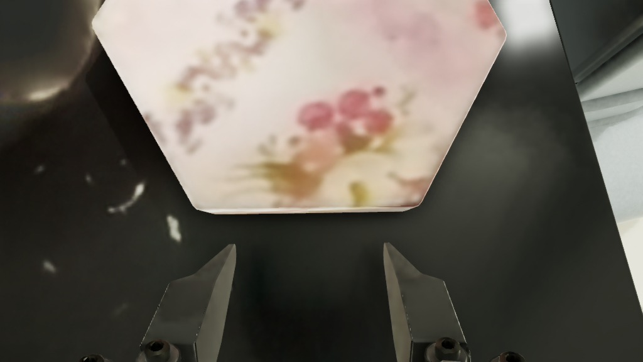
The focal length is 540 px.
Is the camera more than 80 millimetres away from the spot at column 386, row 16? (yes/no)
Yes.
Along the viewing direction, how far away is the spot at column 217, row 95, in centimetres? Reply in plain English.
The distance from the camera to the spot at column 217, row 95 is 19.4 centimetres.
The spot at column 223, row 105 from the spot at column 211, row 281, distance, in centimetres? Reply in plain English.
The spot at column 223, row 105 and the spot at column 211, row 281 are 7.3 centimetres apart.
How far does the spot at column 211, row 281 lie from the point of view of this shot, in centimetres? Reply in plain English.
The distance between the lens and the spot at column 211, row 281 is 14.5 centimetres.
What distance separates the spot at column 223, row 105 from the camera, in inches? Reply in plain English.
Looking through the camera, the spot at column 223, row 105 is about 7.6 inches away.
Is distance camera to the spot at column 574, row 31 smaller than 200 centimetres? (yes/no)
Yes.
